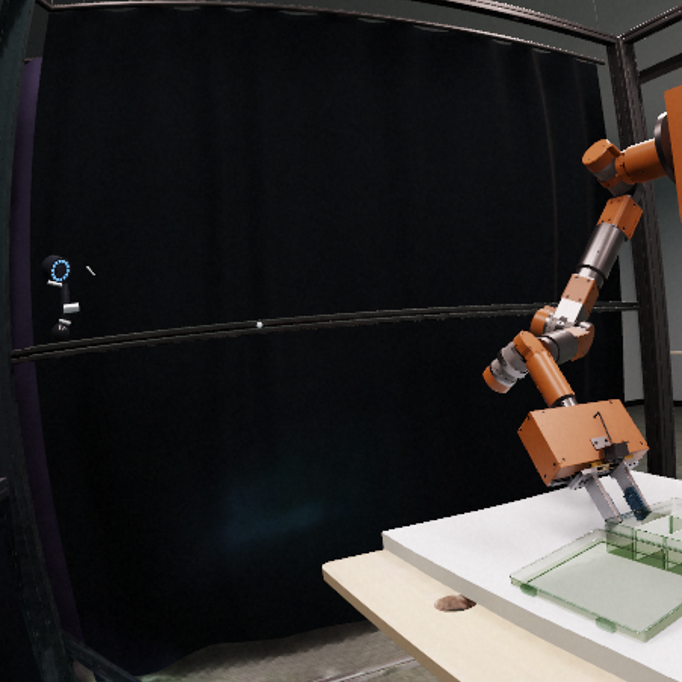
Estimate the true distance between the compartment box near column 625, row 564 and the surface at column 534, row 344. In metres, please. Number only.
0.39

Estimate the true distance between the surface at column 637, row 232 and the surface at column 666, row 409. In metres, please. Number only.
0.65

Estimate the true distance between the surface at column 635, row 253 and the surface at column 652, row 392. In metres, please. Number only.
0.51

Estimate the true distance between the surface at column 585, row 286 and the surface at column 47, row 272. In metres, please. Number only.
1.22

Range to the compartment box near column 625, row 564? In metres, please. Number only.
0.56

